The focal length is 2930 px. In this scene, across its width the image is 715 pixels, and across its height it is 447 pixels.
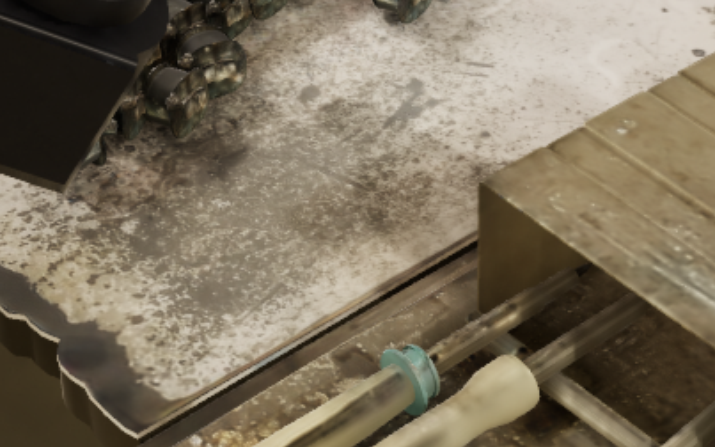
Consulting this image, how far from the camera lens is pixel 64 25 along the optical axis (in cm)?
110.4

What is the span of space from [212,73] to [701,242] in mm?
348

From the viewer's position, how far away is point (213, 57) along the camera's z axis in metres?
1.538

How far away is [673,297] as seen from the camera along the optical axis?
126.2cm

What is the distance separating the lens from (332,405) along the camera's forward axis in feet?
4.260

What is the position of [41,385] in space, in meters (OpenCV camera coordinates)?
(-0.291, 0.150, 2.707)

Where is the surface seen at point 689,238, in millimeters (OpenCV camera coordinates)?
(147, 7, 1292)

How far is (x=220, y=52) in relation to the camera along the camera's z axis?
60.55 inches

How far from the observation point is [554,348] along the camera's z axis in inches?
52.07

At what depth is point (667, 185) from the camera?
4.328 feet

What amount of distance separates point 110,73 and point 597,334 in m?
0.319

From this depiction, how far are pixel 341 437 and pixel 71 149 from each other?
0.745 ft

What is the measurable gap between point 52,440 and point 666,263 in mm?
1442

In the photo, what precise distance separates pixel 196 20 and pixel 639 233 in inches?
14.30

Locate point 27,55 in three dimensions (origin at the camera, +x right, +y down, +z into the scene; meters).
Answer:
(-0.124, -0.063, 1.098)

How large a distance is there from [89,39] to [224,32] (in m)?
0.452

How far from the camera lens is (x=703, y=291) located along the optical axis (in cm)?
126.5

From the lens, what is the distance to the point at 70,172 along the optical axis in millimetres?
1139
